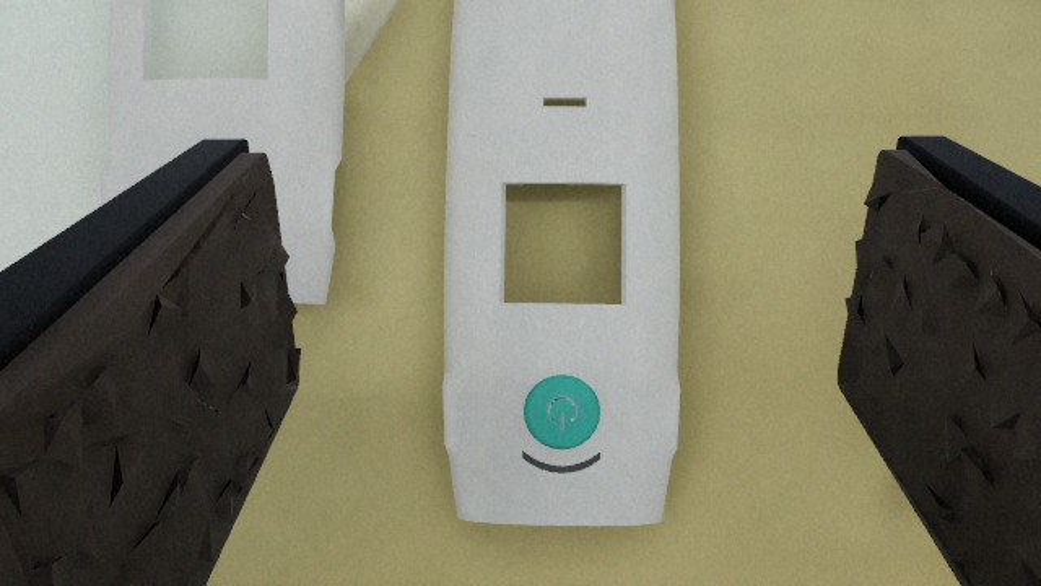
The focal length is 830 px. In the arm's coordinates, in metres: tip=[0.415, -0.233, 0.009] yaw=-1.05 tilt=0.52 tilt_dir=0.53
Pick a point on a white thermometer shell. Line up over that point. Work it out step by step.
White thermometer shell: pixel (568, 388)
Going straight down, the gripper lands at: (555, 305)
Offset right in the picture ≈ 0.001 m
Offset up in the picture ≈ -0.014 m
Picture right, in the arm's axes = (cos(yaw), sin(yaw)) = (cos(-1.05), sin(-1.05)) = (0.498, -0.867)
Picture up, in the arm's axes = (-sin(yaw), cos(yaw)) = (0.867, 0.498)
Move = offset right × picture right + offset up × picture up = 0.001 × (0.498, -0.867) + (-0.014) × (0.867, 0.498) = (-0.012, -0.008) m
New position = tip + move = (0.415, -0.233) + (-0.012, -0.008) = (0.403, -0.241) m
Length of the move = √((-0.012)² + (-0.008)²) = 0.014 m
Lined up before the move (within 0.02 m)? 0.014 < 0.02, so yes
